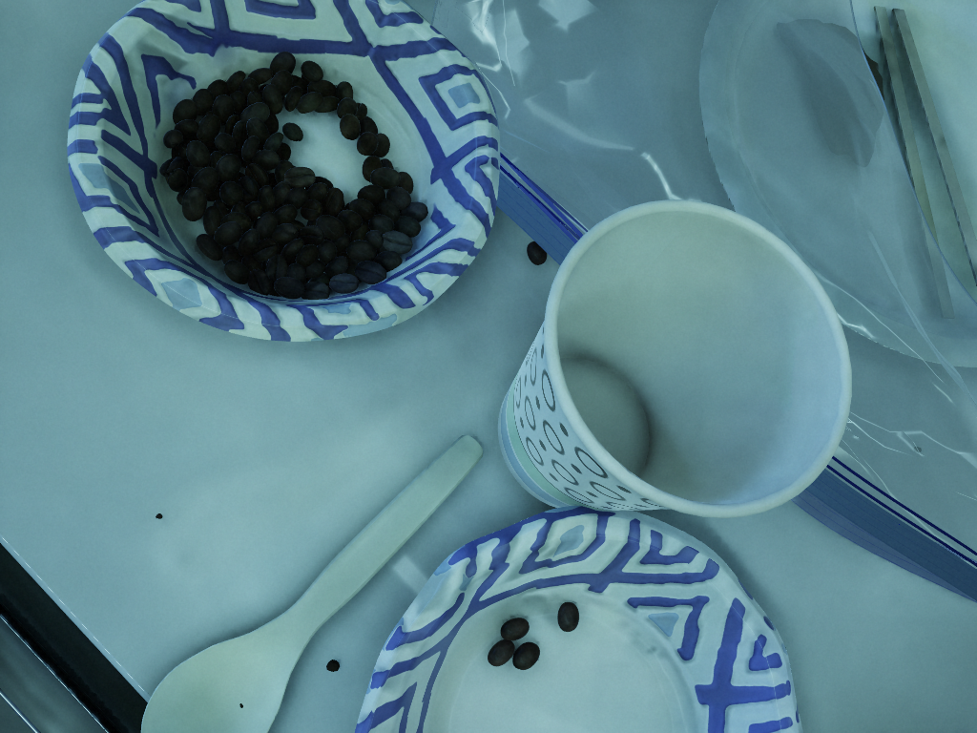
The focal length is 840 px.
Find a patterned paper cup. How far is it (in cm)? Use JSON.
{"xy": [720, 321], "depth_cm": 27.5}
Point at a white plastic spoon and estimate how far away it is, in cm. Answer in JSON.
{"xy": [277, 647], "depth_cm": 28.0}
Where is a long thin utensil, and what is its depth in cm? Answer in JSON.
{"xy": [945, 161], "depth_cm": 39.2}
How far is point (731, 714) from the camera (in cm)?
29.7
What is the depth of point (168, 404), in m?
0.30
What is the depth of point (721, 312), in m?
0.27
